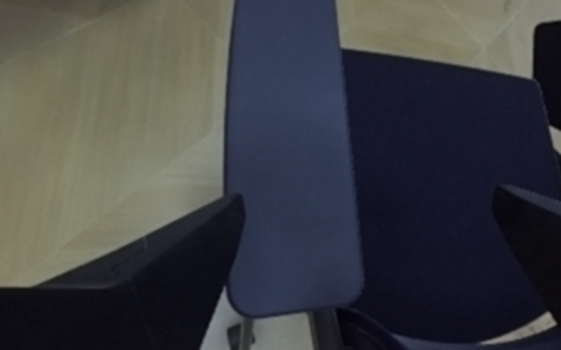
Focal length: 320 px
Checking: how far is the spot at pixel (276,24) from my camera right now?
Somewhere near 20.0cm.
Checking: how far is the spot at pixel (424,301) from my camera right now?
Somewhere near 36.6cm.
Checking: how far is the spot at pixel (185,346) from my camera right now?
Somewhere near 8.3cm.
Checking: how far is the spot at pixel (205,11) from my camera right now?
Somewhere near 96.4cm.
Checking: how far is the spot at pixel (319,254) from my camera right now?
Somewhere near 17.0cm.
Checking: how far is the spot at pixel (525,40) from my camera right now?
Somewhere near 113.8cm.
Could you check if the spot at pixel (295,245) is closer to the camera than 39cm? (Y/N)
Y
